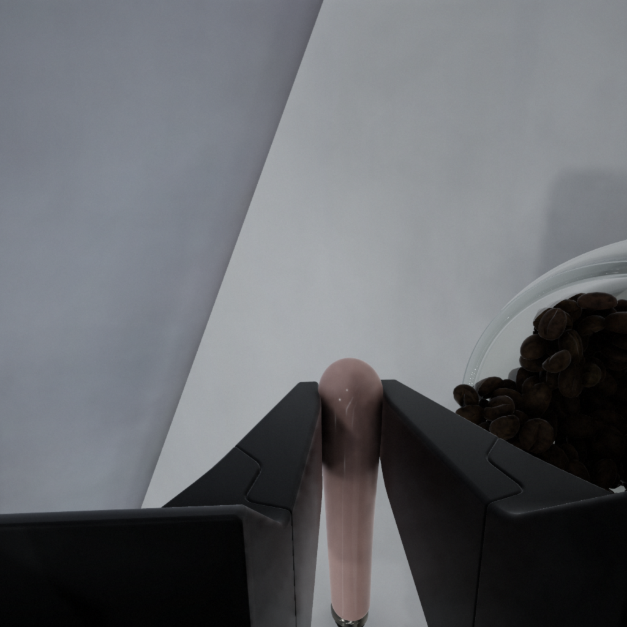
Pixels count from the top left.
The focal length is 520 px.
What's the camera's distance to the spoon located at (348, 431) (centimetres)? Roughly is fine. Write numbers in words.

ten centimetres

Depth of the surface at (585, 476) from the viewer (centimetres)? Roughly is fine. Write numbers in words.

fourteen centimetres

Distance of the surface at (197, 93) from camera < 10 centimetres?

no

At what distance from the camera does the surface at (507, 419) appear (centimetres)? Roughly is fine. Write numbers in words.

fourteen centimetres

